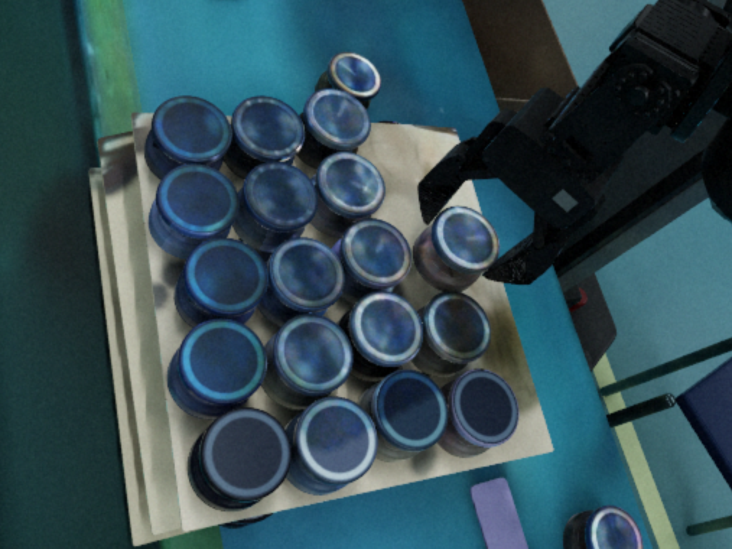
true width of the dark spool-shaped cylinder located at (250, 457):
72 mm
the dark spool-shaped cylinder located at (250, 457) distance from viewpoint:
522 mm
